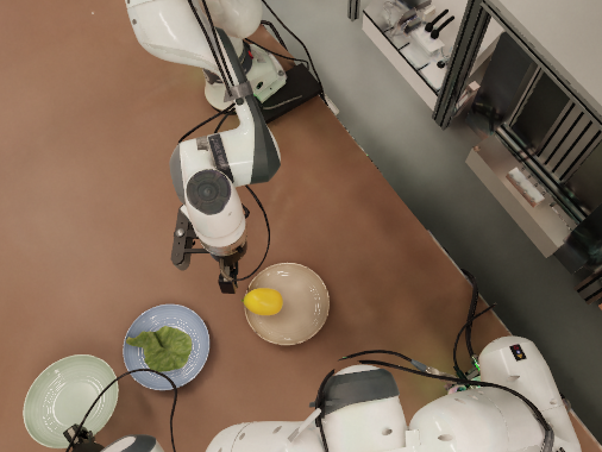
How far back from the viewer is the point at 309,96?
5.212 ft

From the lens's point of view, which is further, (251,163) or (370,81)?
(370,81)

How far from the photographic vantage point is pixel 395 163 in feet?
7.764

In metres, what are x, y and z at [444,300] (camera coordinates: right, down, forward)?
(0.342, 0.177, 1.372)

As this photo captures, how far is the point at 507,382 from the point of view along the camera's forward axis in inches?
35.67

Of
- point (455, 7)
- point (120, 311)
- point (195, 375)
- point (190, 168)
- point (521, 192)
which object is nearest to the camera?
point (190, 168)

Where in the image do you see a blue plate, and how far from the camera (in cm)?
(167,312), 136.9 cm

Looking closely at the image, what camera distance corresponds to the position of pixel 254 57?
151.5 centimetres

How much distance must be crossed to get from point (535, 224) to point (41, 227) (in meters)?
1.659

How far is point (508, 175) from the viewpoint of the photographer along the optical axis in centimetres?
217.5

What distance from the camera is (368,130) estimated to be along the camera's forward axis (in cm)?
243.2

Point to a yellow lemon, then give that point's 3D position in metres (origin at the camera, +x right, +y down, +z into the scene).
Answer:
(269, 301), at (-0.072, 0.172, 1.315)

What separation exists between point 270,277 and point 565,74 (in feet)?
3.315

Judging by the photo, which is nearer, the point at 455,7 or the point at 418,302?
the point at 418,302

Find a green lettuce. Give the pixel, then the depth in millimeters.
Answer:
[161,349], 1337 millimeters

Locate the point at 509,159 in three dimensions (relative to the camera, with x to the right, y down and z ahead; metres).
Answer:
(0.801, -0.253, 2.227)

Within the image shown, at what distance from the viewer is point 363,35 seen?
262.7 centimetres

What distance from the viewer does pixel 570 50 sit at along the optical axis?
64.80 inches

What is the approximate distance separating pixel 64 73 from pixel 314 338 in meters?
1.038

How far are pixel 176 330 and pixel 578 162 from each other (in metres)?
1.462
